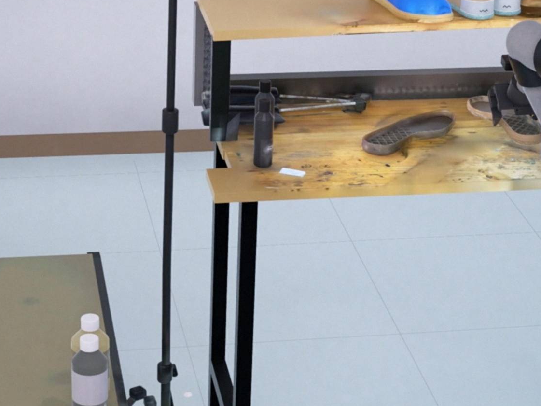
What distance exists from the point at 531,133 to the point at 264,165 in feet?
1.888

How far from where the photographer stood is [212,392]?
4161 millimetres

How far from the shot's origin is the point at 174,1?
3095mm

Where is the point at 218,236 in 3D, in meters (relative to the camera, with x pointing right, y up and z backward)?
(-0.122, -0.079, -3.986)

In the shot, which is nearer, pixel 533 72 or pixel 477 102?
pixel 533 72

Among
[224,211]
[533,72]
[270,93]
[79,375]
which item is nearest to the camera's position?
[533,72]

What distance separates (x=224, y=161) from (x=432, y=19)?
629 millimetres

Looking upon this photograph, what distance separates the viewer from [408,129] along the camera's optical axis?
3739 mm

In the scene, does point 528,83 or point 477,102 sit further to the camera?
point 477,102

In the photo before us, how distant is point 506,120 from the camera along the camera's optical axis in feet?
11.973

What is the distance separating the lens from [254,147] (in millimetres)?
3516

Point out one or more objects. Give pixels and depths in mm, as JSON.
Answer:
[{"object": "clear bottle", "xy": [87, 358], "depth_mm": 3284}, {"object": "black bottle", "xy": [259, 139], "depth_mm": 3498}, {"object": "black tripod stand", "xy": [170, 125], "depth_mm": 3185}, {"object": "brown shoe sole", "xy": [410, 129], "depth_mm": 3739}]

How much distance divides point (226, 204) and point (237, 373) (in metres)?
0.444

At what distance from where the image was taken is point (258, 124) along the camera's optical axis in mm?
3486

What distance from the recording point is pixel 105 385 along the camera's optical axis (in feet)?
10.885

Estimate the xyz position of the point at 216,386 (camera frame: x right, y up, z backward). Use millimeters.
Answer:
(-129, -440, -4043)

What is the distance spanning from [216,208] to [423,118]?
0.540 metres

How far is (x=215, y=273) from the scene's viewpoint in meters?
4.025
